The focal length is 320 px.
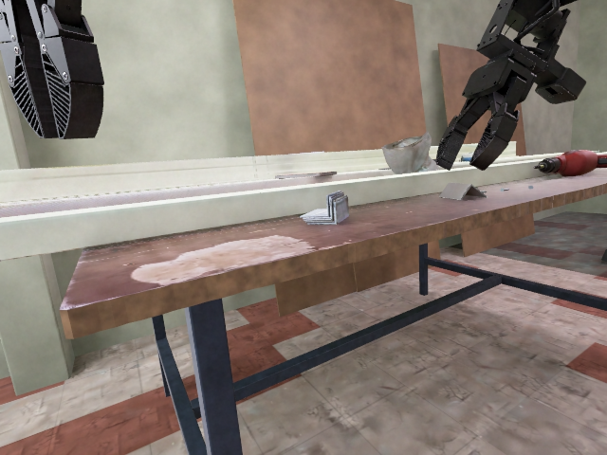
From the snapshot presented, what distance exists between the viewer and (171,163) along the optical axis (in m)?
0.797

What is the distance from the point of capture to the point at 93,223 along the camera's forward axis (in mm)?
344

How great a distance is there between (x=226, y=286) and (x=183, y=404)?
0.867 metres

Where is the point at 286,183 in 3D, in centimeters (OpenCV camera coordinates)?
(-3.9, -10.5, 76.7)

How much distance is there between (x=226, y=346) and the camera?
0.404m

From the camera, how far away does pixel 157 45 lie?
1719 millimetres

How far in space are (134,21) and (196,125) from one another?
57.1cm

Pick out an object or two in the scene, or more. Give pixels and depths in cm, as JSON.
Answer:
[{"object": "long cream-white beam", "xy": [181, 219], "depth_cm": 38.6}, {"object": "grey metal angle bracket", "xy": [450, 193], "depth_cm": 51.8}, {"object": "red electric drill", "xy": [585, 162], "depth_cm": 70.3}]

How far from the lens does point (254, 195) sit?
42.6 centimetres

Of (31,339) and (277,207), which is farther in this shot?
(31,339)

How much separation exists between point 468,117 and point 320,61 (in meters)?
1.810

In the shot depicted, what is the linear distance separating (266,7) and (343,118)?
804mm

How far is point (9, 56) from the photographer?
247 millimetres

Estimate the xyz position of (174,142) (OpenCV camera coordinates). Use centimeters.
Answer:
(-72.9, -47.8, 181.6)

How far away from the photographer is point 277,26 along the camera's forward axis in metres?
1.942

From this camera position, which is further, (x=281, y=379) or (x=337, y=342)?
(x=337, y=342)

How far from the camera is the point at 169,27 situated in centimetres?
173.6

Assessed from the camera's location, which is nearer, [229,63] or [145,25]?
[145,25]
